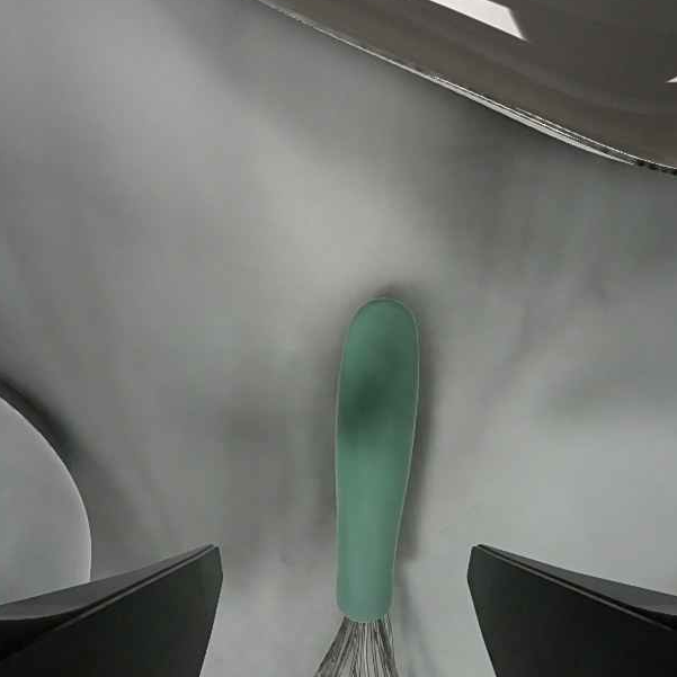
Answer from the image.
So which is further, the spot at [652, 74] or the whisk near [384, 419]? The whisk near [384, 419]
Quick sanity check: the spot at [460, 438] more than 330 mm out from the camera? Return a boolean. False
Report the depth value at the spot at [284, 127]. Around 128 mm
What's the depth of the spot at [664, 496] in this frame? Around 165 mm
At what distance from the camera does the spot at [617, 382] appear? Around 148 mm
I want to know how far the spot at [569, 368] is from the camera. Around 148 mm
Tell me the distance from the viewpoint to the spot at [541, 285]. Around 137 mm
